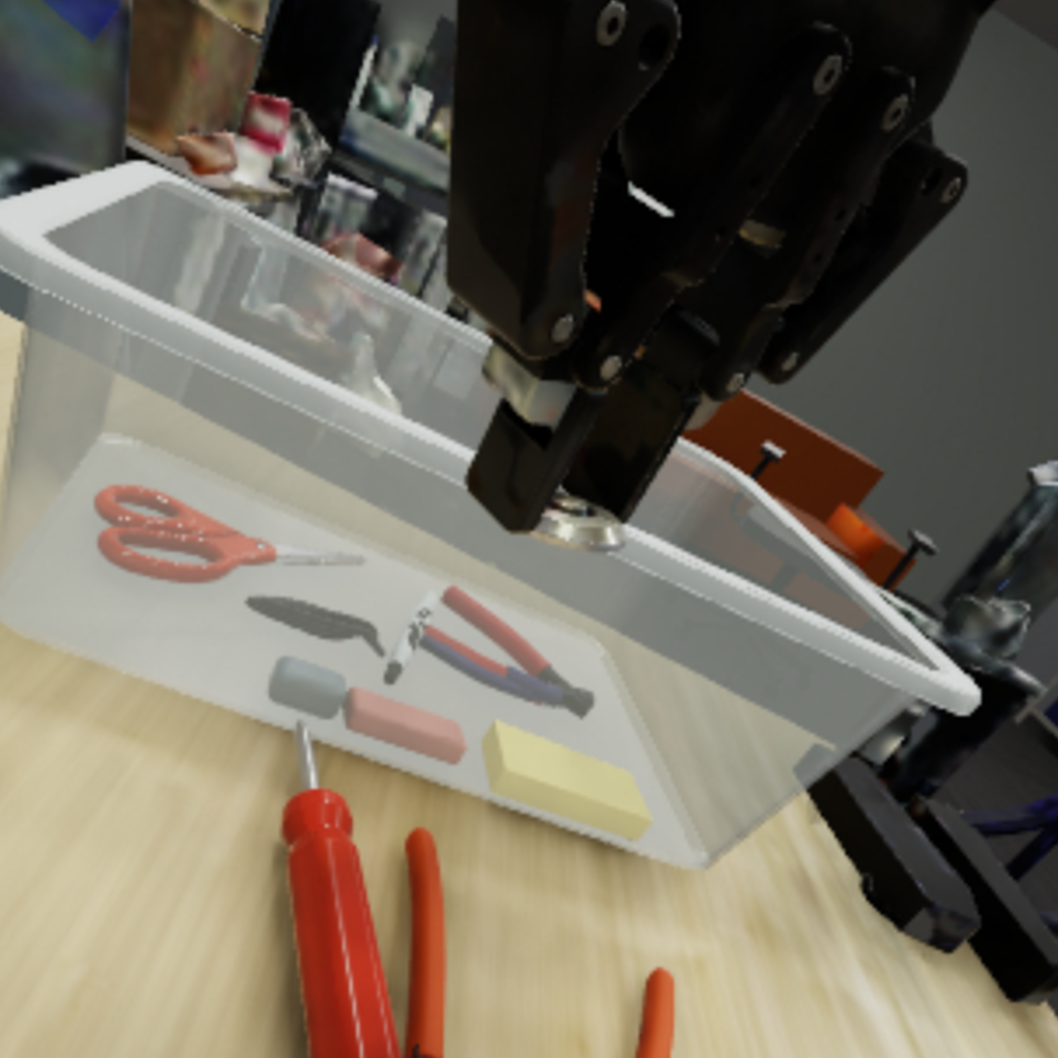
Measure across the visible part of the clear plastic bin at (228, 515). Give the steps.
Real size ≈ 33.3 cm
Edge pixels: (17, 364), (830, 771)
Size in the image = √((830 − 17)² + (771 − 364)²) = 909 px
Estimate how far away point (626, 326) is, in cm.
17.3
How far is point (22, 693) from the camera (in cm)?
31.2
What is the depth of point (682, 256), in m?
0.163
